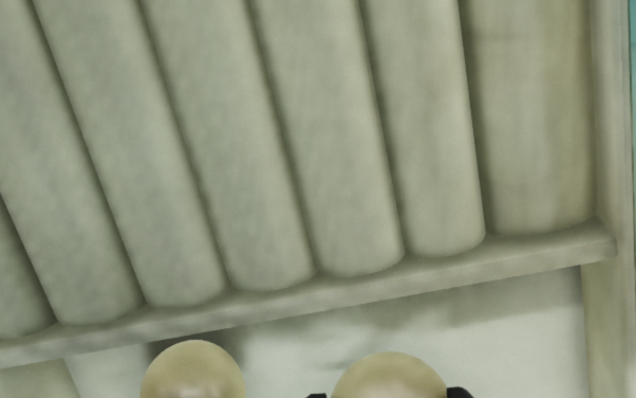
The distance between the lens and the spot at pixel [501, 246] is 4.1 inches.
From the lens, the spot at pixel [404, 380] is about 4.1 inches away.
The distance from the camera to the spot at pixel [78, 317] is 4.3 inches.
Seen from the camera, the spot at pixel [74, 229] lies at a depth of 4.0 inches.
